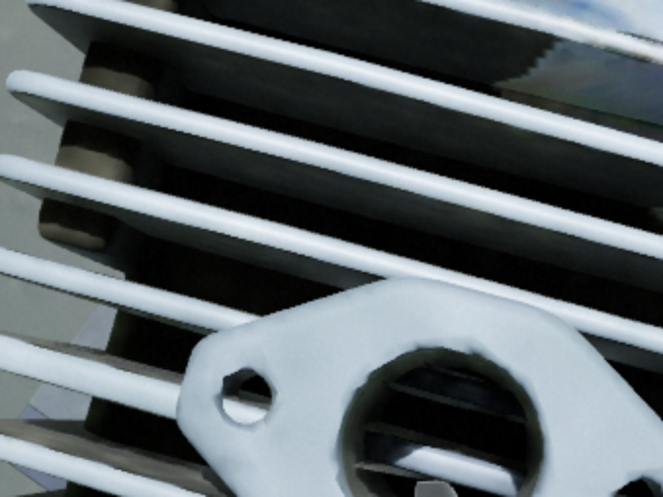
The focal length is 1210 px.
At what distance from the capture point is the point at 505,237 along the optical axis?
0.153 meters

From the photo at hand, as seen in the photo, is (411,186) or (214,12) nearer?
(411,186)

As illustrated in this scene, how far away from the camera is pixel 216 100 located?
17.2 cm

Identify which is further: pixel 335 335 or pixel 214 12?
pixel 214 12

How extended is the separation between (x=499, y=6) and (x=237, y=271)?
0.052 metres

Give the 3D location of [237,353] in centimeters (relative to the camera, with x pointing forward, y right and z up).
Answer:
(13.8, -1.1, -1.2)

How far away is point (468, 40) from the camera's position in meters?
0.152

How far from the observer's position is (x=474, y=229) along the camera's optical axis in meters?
0.154

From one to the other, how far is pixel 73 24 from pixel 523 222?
0.061 meters

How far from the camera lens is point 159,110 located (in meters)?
0.145

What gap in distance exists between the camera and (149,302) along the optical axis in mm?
143

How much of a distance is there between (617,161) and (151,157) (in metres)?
0.062

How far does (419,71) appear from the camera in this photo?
0.169m

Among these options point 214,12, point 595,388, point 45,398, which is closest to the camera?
point 595,388

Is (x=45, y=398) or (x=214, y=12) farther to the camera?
(x=45, y=398)

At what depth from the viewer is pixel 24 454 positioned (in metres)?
0.144

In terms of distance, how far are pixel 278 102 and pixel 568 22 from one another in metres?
0.042

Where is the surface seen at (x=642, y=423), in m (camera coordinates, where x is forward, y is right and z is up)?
(0.131, 0.035, -0.019)

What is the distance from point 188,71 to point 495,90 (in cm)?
4.2

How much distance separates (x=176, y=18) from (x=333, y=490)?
0.192 ft

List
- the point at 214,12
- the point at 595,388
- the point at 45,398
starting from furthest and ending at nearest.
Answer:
the point at 45,398 > the point at 214,12 > the point at 595,388

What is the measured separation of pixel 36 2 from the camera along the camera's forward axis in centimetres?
15.0

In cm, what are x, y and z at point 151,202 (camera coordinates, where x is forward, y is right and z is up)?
(14.4, -2.1, 0.5)
